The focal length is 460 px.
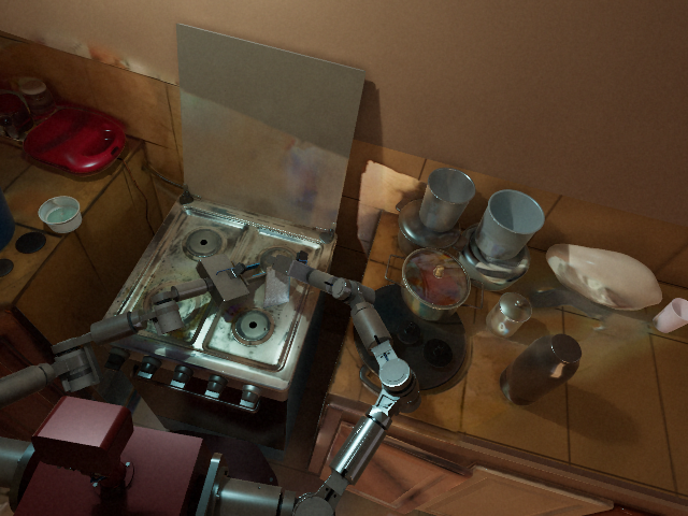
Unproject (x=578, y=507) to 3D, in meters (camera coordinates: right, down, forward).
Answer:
(0.625, 0.666, 1.237)

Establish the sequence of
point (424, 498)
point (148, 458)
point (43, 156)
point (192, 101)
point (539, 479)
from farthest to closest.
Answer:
point (424, 498)
point (43, 156)
point (192, 101)
point (539, 479)
point (148, 458)

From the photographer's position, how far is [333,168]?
1345mm

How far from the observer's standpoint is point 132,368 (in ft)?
4.49

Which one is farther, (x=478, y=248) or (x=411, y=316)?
(x=478, y=248)

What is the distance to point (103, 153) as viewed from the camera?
57.47 inches

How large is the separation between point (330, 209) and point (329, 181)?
0.10 meters

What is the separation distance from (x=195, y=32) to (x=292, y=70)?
0.878 ft

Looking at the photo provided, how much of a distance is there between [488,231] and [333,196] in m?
0.46

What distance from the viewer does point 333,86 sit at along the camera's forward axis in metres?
1.20

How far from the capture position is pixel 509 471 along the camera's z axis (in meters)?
1.19

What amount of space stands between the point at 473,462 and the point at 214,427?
96.6 centimetres

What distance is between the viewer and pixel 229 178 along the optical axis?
1.44 m

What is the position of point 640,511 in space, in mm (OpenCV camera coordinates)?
(749, 641, 1175)

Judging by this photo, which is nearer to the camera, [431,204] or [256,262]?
[431,204]

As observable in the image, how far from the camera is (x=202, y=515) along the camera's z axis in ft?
2.65

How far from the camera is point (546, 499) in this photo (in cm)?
125.0
